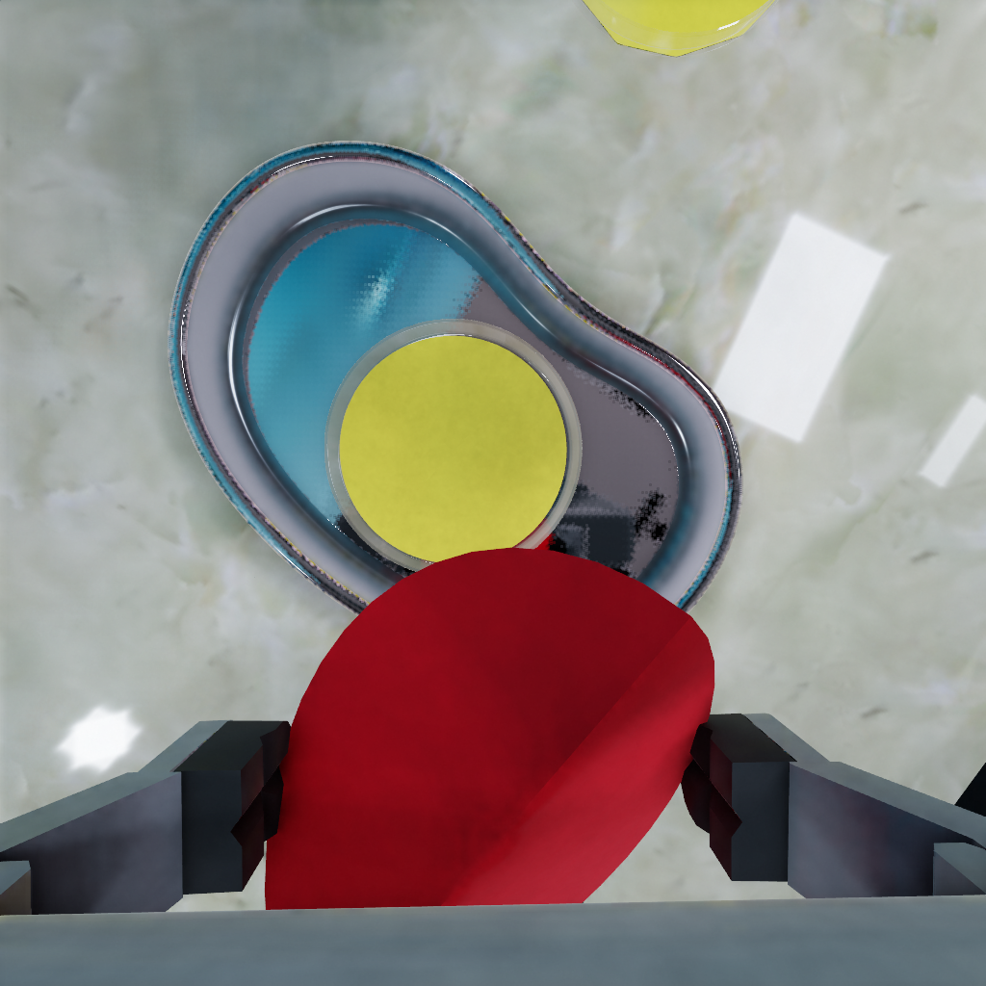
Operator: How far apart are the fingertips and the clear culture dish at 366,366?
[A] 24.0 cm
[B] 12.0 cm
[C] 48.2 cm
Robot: B
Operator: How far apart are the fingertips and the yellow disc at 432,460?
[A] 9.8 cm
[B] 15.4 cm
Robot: A
